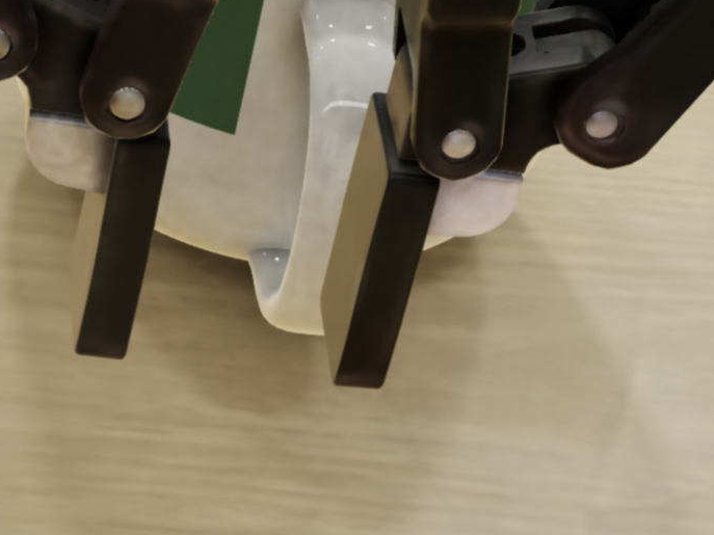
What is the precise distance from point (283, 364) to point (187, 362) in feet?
0.063

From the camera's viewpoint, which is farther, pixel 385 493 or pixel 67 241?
pixel 67 241

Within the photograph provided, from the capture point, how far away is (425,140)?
16.50 inches

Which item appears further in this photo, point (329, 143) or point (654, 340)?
point (654, 340)

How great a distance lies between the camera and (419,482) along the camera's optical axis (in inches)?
23.61

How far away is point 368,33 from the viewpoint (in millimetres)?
574

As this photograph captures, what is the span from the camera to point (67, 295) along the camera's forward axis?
62.5cm

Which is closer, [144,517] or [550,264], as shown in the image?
[144,517]

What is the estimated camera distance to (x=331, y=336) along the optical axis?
17.77 inches

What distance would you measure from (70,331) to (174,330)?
0.021 meters

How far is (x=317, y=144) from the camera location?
1.846 feet

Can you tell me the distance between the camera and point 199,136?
602mm

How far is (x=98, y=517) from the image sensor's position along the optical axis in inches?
22.53

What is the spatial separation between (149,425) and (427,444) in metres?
0.054

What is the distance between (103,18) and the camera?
412 mm

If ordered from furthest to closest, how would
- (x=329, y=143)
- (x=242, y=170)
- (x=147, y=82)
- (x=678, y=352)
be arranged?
(x=678, y=352) → (x=242, y=170) → (x=329, y=143) → (x=147, y=82)

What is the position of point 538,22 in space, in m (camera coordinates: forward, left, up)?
(0.432, -0.024, 0.033)

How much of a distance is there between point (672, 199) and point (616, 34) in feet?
0.859

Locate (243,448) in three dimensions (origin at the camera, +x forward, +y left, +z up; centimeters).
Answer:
(59.7, 2.1, -3.4)

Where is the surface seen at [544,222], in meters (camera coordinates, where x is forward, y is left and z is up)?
(0.681, -0.040, 0.009)

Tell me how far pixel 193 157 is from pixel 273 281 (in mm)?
28

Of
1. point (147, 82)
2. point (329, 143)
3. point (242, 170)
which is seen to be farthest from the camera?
point (242, 170)

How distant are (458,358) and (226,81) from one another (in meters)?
0.080
